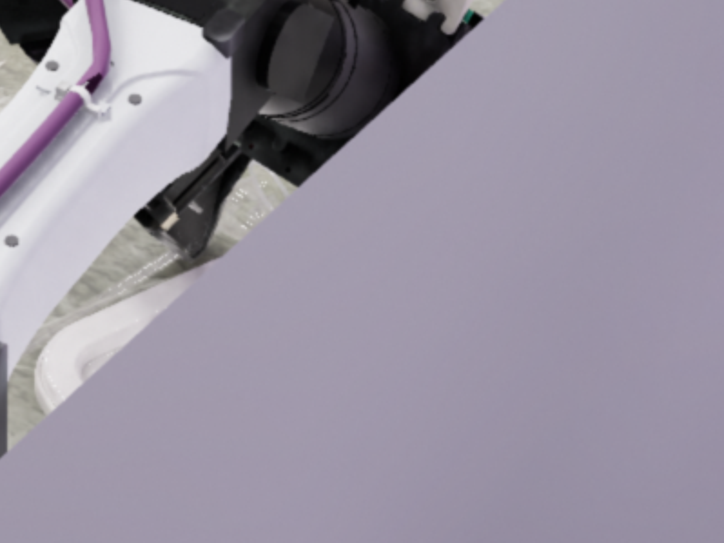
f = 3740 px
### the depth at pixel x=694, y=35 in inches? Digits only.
34.2

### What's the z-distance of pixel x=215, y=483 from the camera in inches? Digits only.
30.7

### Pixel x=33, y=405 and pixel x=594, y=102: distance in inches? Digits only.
39.4

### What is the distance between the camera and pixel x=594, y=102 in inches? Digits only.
33.1

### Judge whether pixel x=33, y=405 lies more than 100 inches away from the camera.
Nope.

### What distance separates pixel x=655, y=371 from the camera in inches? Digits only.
38.0

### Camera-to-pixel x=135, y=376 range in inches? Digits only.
28.5

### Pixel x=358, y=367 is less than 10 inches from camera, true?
Nope.

